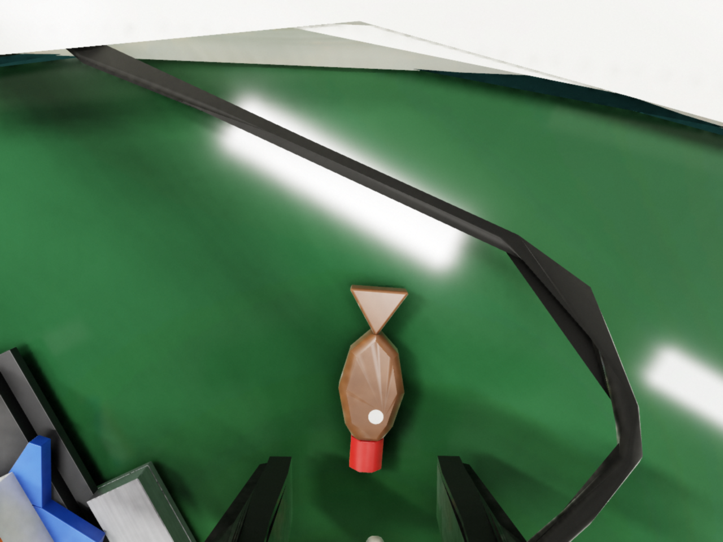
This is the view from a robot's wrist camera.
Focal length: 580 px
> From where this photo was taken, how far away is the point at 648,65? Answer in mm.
154
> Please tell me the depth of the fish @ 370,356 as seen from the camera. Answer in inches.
7
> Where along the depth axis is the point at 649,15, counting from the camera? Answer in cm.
15
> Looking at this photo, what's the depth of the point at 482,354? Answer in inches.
8
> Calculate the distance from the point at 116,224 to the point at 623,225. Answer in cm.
17
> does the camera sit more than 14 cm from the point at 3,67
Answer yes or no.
Yes
